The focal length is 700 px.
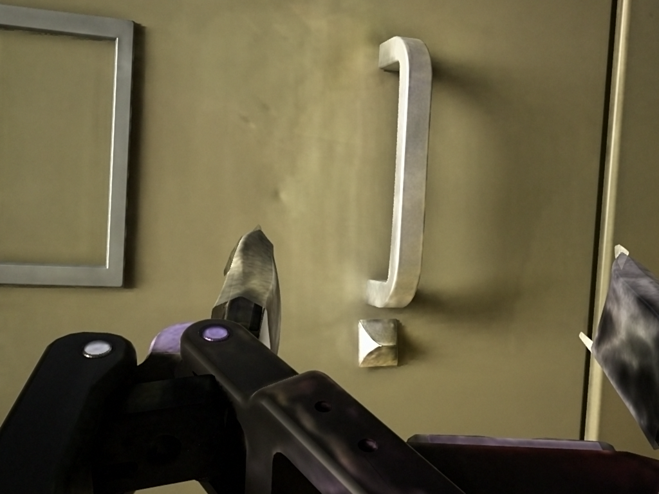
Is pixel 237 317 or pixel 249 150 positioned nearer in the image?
pixel 237 317

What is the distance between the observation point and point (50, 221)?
23.0 centimetres

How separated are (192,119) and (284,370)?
151 millimetres

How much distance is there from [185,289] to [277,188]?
48 mm

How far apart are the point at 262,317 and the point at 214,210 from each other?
12.2cm

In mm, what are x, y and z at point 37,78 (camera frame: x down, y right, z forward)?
(-54, -94, 226)

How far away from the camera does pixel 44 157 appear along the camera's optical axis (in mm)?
228

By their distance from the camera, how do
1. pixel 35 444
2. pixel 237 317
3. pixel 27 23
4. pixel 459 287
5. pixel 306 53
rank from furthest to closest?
pixel 459 287 > pixel 306 53 > pixel 27 23 > pixel 237 317 > pixel 35 444

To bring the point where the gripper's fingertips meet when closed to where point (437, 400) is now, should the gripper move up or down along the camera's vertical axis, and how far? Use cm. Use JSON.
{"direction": "down", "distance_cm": 5.2}

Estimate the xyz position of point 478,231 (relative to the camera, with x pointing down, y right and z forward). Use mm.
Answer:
(-6, 58, 271)

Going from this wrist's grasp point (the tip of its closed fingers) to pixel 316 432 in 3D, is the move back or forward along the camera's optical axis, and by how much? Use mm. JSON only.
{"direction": "back", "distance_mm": 85}

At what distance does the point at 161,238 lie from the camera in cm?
23.9

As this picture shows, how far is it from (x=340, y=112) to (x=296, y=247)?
2.03 inches

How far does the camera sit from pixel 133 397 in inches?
4.13

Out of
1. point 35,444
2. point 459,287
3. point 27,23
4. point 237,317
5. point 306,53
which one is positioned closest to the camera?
point 35,444

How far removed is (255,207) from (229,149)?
2.2 cm

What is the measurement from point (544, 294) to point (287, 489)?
0.666 ft

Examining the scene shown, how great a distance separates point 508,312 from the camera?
0.277 metres

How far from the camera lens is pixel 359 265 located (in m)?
0.259

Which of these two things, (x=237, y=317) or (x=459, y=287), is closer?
(x=237, y=317)

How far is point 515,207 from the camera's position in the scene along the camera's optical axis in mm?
275

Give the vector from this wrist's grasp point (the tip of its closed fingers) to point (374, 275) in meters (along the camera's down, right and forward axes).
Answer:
(0.004, -0.009, 0.087)

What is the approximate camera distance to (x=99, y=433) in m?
0.103

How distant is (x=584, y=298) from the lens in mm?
285

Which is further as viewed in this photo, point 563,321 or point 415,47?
point 563,321

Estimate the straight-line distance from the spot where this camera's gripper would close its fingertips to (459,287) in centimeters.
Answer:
10.0

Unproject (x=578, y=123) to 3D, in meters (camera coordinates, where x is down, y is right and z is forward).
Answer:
(-0.049, 0.100, 0.280)
